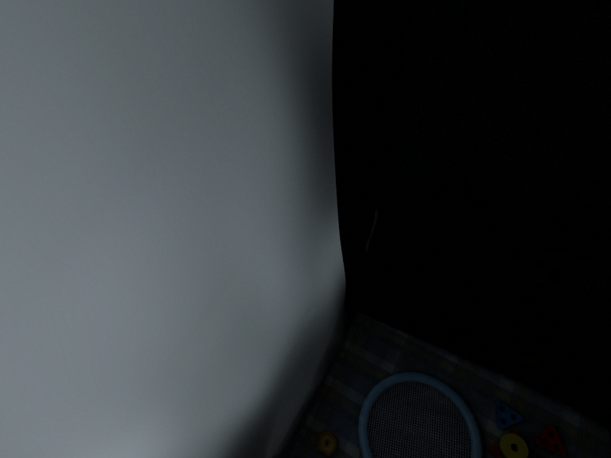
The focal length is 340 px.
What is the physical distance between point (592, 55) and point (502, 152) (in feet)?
0.808

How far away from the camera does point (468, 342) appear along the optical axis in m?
1.452

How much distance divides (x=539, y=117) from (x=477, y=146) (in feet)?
0.472

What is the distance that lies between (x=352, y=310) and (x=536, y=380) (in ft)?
2.677

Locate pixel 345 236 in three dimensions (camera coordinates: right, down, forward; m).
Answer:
(0.173, 0.033, 1.490)

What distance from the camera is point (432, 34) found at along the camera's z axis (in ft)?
2.100

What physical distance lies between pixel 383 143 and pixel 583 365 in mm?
1175

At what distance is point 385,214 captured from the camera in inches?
47.40

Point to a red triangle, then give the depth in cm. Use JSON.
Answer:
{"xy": [551, 444], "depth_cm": 63.2}

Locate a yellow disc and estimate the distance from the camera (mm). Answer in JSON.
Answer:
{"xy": [517, 439], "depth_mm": 616}

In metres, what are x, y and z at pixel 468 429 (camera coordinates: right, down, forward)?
(0.317, 0.389, 0.663)

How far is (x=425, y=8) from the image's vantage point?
1.996 feet

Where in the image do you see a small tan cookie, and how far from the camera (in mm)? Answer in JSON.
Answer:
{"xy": [326, 442], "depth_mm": 695}

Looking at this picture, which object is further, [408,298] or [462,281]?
[408,298]

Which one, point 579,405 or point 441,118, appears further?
point 579,405

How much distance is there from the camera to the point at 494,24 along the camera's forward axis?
58.1 cm

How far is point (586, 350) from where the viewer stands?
1190 millimetres

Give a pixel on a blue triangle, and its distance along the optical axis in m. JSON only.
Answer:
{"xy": [507, 409], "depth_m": 0.672}

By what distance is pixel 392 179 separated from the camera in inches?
40.72

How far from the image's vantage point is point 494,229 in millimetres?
949

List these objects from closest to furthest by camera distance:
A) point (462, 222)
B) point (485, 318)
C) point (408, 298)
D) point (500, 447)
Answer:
1. point (500, 447)
2. point (462, 222)
3. point (485, 318)
4. point (408, 298)

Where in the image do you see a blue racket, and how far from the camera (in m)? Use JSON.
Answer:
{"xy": [460, 404], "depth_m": 0.683}
